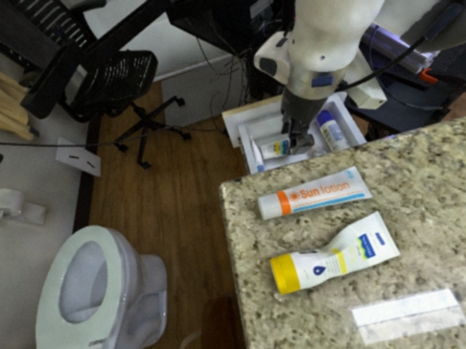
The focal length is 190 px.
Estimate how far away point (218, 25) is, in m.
0.73
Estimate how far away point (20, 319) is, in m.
0.88
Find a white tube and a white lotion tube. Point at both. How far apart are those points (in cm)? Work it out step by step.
White tube: at (351, 189), depth ~ 27.3 cm
White lotion tube: at (365, 250), depth ~ 24.4 cm
Difference across the image ~ 7.8 cm
Depth difference = 27.3 - 24.4 = 2.9 cm
Distance = sqrt(difference across the image**2 + depth difference**2) = sqrt(7.8**2 + 2.9**2) = 8.3 cm
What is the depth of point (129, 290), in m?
0.73
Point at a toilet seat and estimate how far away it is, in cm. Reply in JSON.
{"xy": [88, 331], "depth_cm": 66.2}
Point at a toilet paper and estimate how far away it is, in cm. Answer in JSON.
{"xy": [8, 200], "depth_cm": 85.8}
